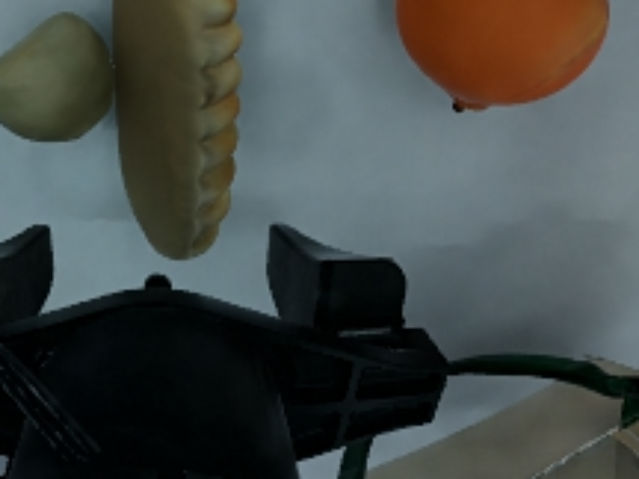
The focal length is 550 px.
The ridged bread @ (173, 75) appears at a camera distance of 19.4 cm.
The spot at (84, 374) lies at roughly 9.1 cm from the camera.
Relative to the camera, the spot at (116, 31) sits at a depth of 20.6 cm.
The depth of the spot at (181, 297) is 11.2 cm.
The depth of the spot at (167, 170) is 22.2 cm.
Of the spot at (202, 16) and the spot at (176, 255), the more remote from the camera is the spot at (176, 255).
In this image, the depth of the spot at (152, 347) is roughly 9.7 cm.
